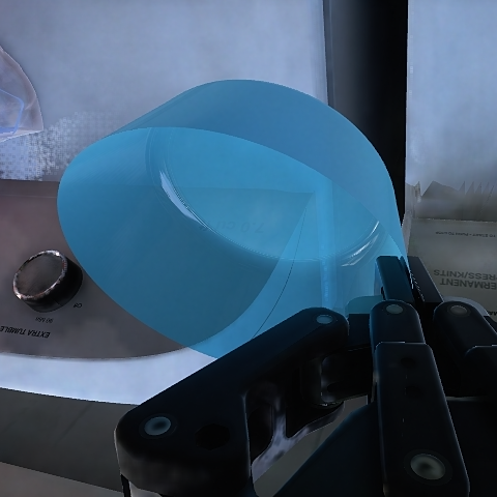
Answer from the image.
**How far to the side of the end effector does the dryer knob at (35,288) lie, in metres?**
0.254 metres left.

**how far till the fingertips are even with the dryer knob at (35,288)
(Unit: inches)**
8.3 inches.

